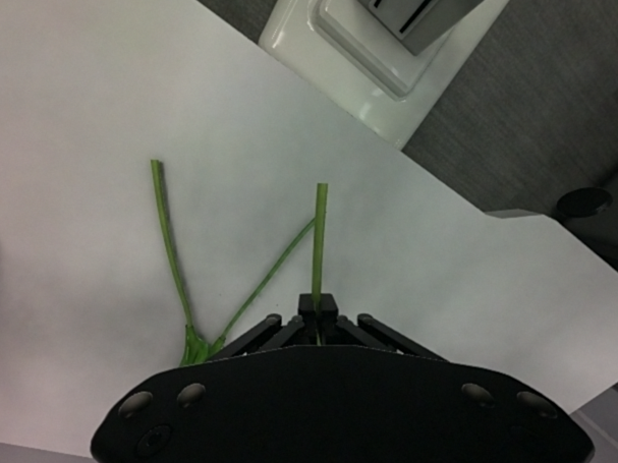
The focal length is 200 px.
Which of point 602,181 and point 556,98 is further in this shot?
point 602,181

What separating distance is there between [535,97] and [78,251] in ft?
4.949

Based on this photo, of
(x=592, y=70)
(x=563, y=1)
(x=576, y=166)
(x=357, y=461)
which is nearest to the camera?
(x=357, y=461)

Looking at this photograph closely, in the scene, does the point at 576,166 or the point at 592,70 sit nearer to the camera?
the point at 592,70

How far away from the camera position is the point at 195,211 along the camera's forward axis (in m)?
0.175

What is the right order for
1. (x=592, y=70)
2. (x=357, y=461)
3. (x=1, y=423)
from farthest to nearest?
(x=592, y=70)
(x=1, y=423)
(x=357, y=461)

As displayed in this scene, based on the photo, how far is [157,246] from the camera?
0.183 metres

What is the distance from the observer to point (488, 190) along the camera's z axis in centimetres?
100.8

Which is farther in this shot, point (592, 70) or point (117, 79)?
point (592, 70)

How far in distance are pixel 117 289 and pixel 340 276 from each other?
0.231 m

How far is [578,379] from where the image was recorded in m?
0.329

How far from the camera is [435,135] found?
34.92 inches

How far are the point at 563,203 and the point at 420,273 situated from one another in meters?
1.435

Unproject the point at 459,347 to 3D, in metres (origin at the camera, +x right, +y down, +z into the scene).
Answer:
(0.204, 0.157, 0.276)

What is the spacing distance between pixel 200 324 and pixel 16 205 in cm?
18.8

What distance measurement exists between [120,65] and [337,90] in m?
0.509

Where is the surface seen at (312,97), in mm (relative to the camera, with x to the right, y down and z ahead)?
(2, -107, 153)

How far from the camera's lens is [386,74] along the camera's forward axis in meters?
0.493

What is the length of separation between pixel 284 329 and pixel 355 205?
142 millimetres

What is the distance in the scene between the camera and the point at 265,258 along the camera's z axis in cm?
19.9

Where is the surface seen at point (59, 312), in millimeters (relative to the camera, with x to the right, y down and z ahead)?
(-261, 85, 198)

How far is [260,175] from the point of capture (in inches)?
6.70

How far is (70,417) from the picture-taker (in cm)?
25.3
